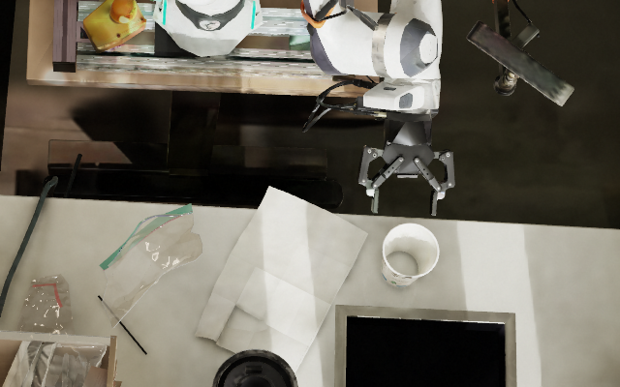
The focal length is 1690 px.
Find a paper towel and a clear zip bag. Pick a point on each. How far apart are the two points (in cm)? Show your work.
Paper towel: at (270, 279), depth ~ 267.9 cm
Clear zip bag: at (170, 241), depth ~ 261.5 cm
Difference in the image plane ~ 16.5 cm
Depth difference = 267.9 - 261.5 = 6.4 cm
Straight-line distance = sqrt(difference in the image plane**2 + depth difference**2) = sqrt(16.5**2 + 6.4**2) = 17.7 cm
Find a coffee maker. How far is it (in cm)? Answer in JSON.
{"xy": [287, 379], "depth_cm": 234.7}
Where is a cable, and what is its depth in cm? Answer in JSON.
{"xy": [47, 188], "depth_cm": 268.5}
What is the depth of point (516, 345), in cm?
269.0
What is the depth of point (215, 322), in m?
2.636
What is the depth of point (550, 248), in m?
2.750
